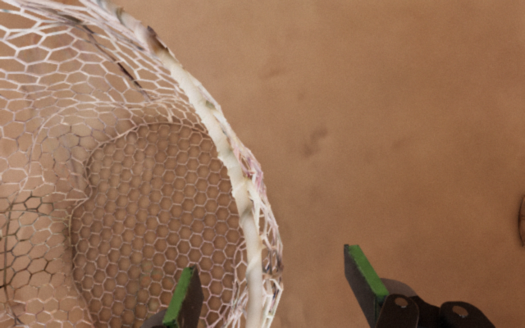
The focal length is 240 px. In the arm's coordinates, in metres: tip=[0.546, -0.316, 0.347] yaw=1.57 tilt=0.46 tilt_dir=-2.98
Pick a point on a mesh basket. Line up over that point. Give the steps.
Mesh basket: pixel (221, 131)
Going straight down, the gripper lands at: (282, 217)
Offset right in the image ≈ -0.019 m
Offset up in the image ≈ 0.080 m
Image right, in the arm's axes = (cos(yaw), sin(yaw)) = (cos(1.57), sin(1.57)) = (0.001, 1.000)
Image up, in the arm's axes = (-sin(yaw), cos(yaw)) = (-1.000, 0.001)
Move = offset right × image right + offset up × image up = -0.019 × (0.001, 1.000) + 0.080 × (-1.000, 0.001) = (-0.080, -0.019) m
Target = tip + move = (0.546, -0.316) + (-0.080, -0.019) = (0.466, -0.335) m
Distance to move = √((-0.080)² + (-0.019)²) = 0.082 m
Lined up to begin with (within 0.02 m)? 0.082 ≥ 0.02, so no
